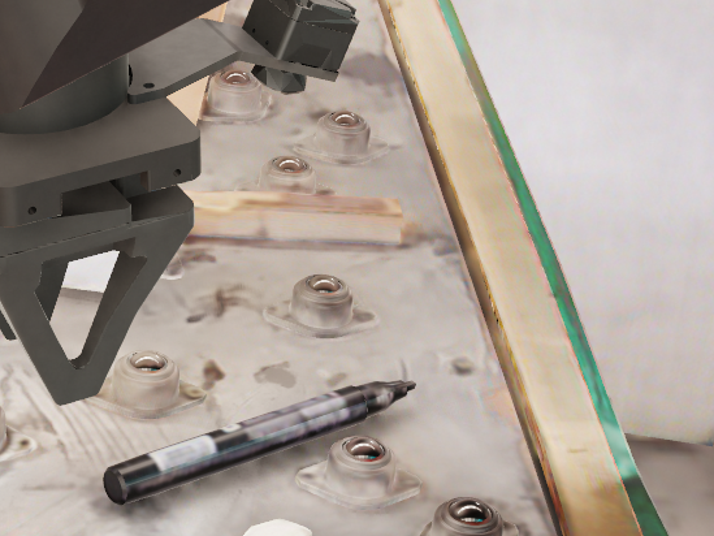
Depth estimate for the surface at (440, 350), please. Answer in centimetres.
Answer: 93.5 centimeters
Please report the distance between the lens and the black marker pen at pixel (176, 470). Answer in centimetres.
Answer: 81.6 centimeters
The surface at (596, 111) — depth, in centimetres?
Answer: 244.3 centimeters
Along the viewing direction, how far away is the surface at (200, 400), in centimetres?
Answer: 87.8 centimeters
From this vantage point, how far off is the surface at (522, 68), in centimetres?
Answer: 243.4 centimeters
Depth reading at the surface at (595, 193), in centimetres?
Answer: 246.8 centimeters
